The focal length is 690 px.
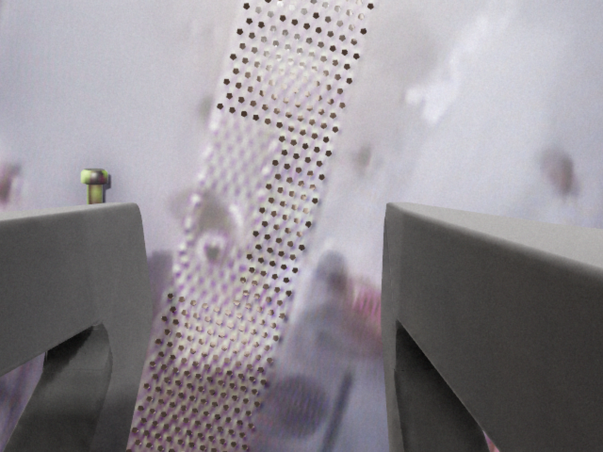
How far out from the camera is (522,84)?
0.380ft

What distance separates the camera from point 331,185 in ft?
0.39

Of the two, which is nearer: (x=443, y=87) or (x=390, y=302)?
(x=390, y=302)

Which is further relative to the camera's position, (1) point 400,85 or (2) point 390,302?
(1) point 400,85

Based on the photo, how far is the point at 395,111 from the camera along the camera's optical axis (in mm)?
116

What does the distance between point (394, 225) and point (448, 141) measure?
2.34 inches

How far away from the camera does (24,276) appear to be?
46mm

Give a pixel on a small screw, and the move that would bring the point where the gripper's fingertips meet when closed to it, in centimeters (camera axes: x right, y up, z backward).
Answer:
[88,176], offset (-3.0, 1.2, -3.5)

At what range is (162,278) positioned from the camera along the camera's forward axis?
0.390 feet

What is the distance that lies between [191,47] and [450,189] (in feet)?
0.16

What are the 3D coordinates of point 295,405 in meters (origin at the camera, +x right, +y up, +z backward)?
(-0.001, -0.032, -0.123)

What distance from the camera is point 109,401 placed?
0.205 feet

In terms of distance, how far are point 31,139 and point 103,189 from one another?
14 millimetres

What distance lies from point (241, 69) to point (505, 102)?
0.04m

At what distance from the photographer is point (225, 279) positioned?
0.392ft

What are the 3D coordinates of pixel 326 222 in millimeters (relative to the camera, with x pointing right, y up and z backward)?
(4, 1, -118)

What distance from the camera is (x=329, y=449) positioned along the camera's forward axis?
124 millimetres
